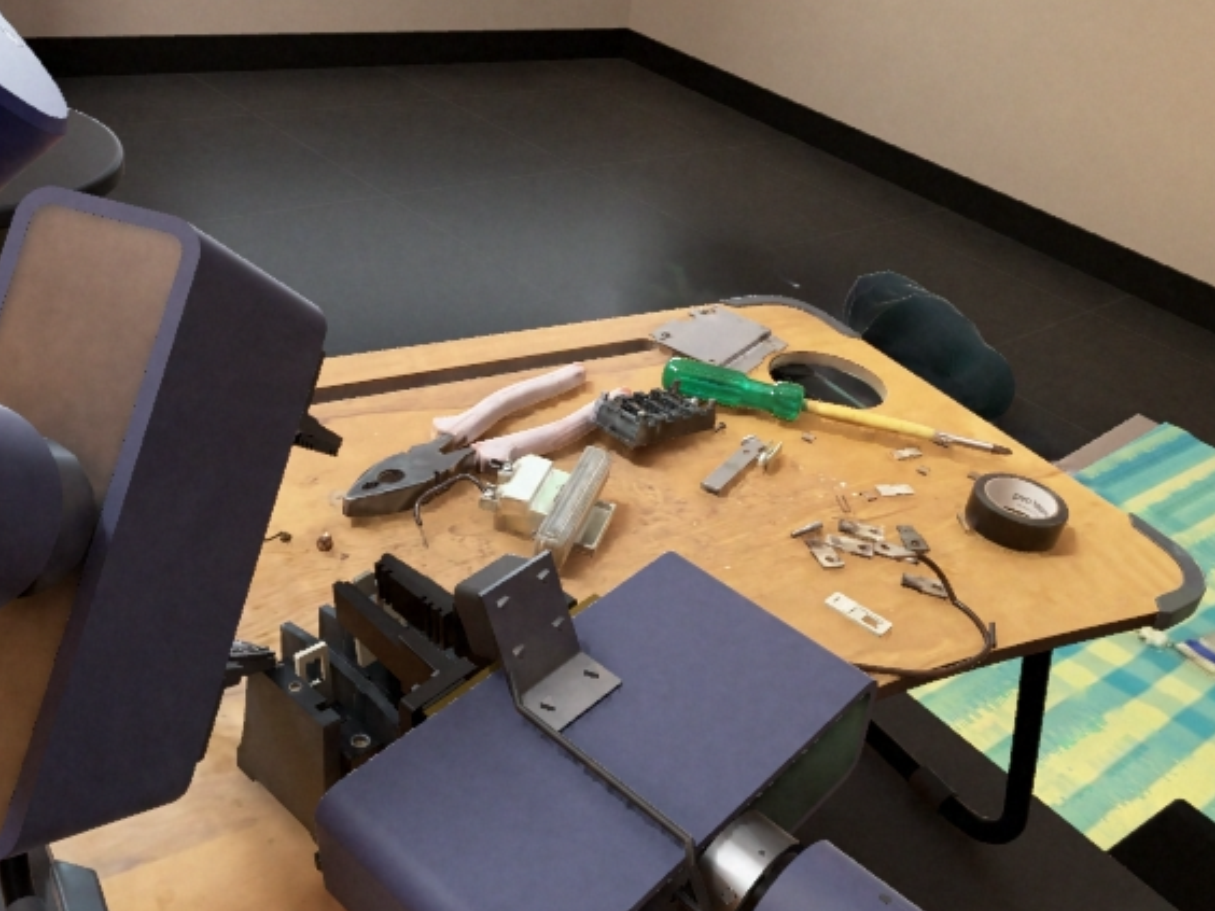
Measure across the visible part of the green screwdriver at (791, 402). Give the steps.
True span ~ 22.1 cm
Opposite edges: (661, 372), (1012, 453)
Apparent span = sqrt((1012 - 661)**2 + (453 - 372)**2) = 360 px
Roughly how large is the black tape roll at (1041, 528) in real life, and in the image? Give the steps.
True span ~ 5.3 cm
Opposite edges: (969, 497), (1063, 528)
Apparent span = sqrt((1063 - 969)**2 + (528 - 497)**2) = 99 px
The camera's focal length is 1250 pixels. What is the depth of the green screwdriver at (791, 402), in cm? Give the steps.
Depth = focal length * true span / apparent span = 1250 * 22.1 / 360 = 76.7 cm
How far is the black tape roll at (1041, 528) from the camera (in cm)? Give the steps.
Depth = focal length * true span / apparent span = 1250 * 5.3 / 99 = 66.9 cm
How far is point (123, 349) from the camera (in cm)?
28.3
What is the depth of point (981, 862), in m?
0.872
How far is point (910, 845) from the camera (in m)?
0.874
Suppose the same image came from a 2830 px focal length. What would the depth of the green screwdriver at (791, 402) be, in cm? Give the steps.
Depth = focal length * true span / apparent span = 2830 * 22.1 / 360 = 173.7 cm
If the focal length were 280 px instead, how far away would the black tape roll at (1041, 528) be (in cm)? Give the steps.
Depth = focal length * true span / apparent span = 280 * 5.3 / 99 = 15.0 cm
